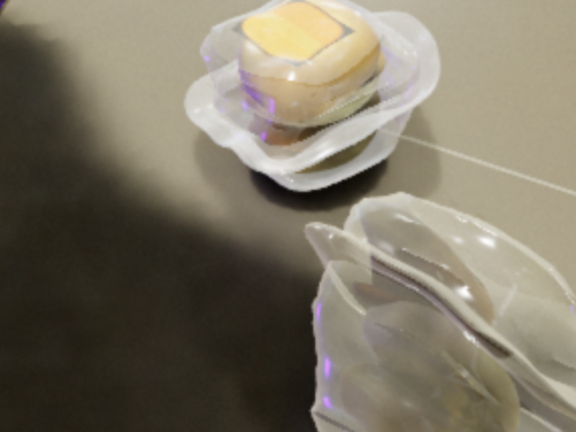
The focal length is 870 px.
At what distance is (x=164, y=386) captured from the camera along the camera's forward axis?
13.9cm

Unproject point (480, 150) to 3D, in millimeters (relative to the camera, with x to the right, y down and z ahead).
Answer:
(38, -13, 170)

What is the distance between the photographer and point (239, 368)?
0.459ft

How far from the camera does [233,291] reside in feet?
0.493

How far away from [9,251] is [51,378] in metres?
0.029

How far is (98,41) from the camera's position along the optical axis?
199 mm

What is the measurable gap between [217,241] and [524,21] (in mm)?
93

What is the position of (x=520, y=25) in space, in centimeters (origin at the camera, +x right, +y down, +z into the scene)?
(5.4, -4.4, 19.7)

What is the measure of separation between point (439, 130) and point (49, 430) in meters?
0.092

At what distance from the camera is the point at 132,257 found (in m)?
0.156

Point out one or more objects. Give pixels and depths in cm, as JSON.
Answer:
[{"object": "wrapped snack", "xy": [482, 342], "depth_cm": 9.9}]

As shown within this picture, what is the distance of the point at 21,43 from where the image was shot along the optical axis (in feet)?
0.654

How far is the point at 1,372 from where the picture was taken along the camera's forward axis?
0.142 m

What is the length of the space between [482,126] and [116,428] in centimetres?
9.2

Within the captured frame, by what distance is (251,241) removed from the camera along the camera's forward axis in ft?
0.517
